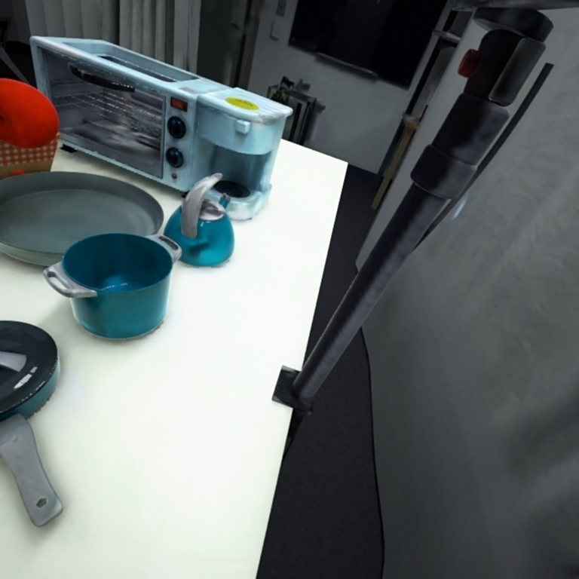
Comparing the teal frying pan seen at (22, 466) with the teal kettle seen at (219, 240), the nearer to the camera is the teal frying pan.
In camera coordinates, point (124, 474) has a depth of 29.0 cm.
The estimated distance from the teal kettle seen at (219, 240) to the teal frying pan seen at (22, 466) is 36.1 cm.
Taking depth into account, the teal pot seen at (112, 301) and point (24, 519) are 18.8 cm apart.
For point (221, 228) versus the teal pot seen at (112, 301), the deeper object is point (221, 228).
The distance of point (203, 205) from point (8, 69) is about 28.1 cm.
